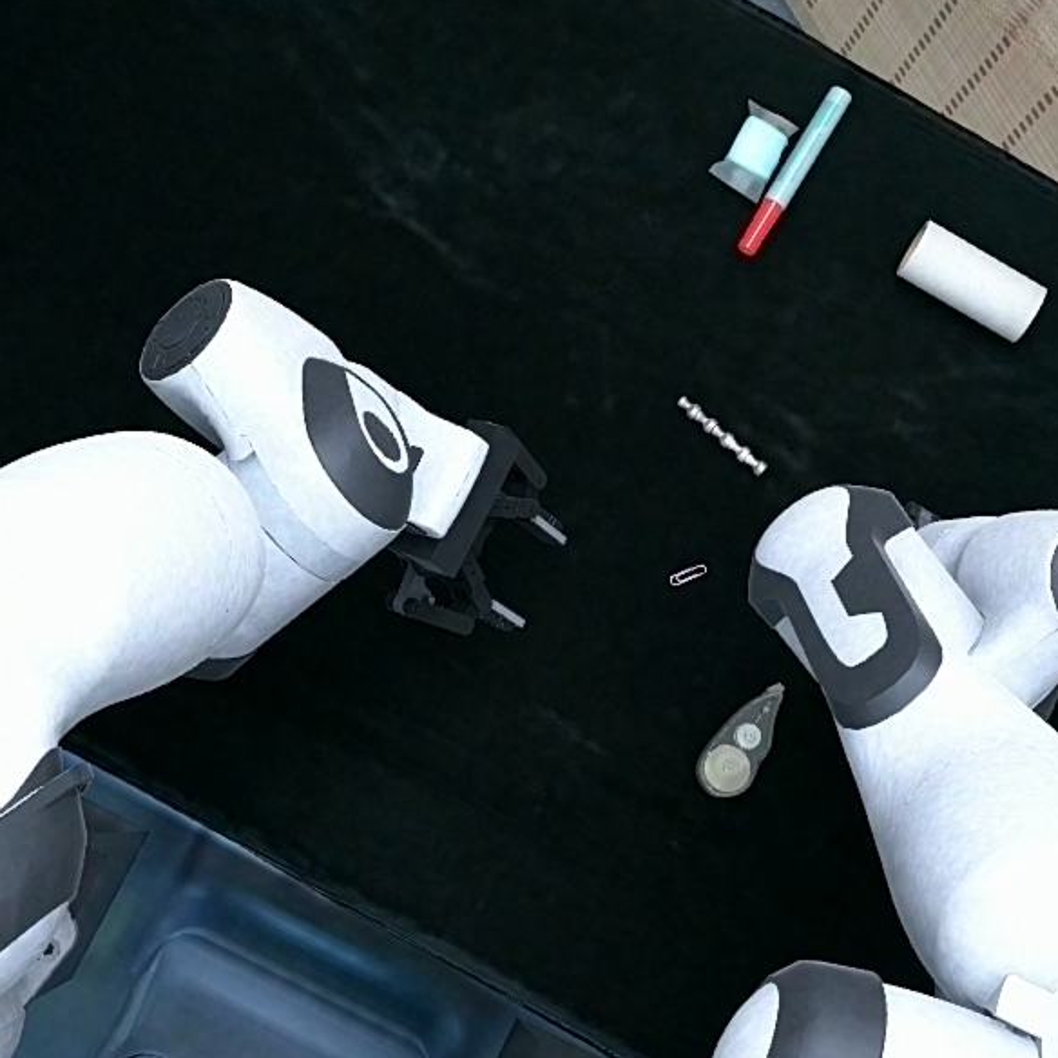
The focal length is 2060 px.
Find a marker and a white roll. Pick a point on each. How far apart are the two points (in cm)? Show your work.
Marker: pixel (823, 125), depth ~ 153.0 cm
White roll: pixel (999, 285), depth ~ 149.5 cm
Gap in the image plane ~ 17.3 cm
Depth gap = 153.0 - 149.5 = 3.5 cm
Total distance = sqrt(gap in the image plane**2 + depth gap**2) = sqrt(17.3**2 + 3.5**2) = 17.7 cm
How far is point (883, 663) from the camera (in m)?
0.972
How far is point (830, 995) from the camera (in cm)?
78.6
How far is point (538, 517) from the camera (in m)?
1.351
